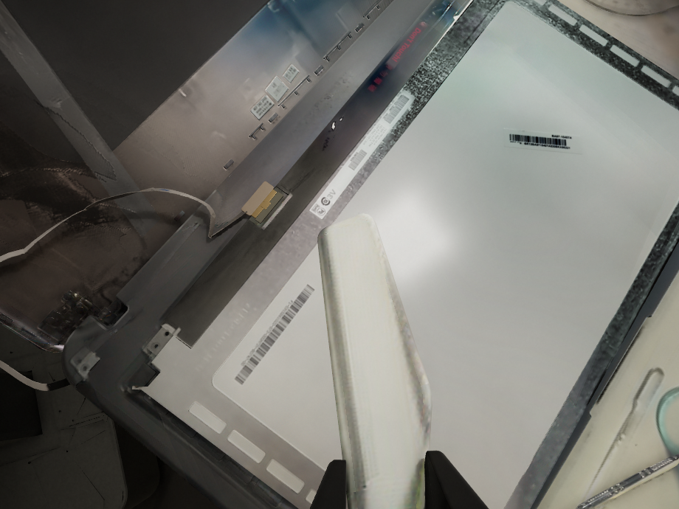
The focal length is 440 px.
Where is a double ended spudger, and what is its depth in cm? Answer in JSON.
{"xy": [664, 465], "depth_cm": 25.8}
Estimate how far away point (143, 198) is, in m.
0.255
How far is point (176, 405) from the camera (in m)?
0.228
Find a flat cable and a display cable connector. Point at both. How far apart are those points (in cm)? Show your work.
Flat cable: pixel (31, 244), depth ≈ 22.3 cm
Display cable connector: pixel (257, 203), depth ≈ 25.3 cm
Difference across the image ≈ 11.1 cm
Depth difference = 25.3 - 22.3 = 3.0 cm
Distance = √(difference across the image² + depth difference²) = √(11.1² + 3.0²) = 11.5 cm
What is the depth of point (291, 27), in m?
0.282
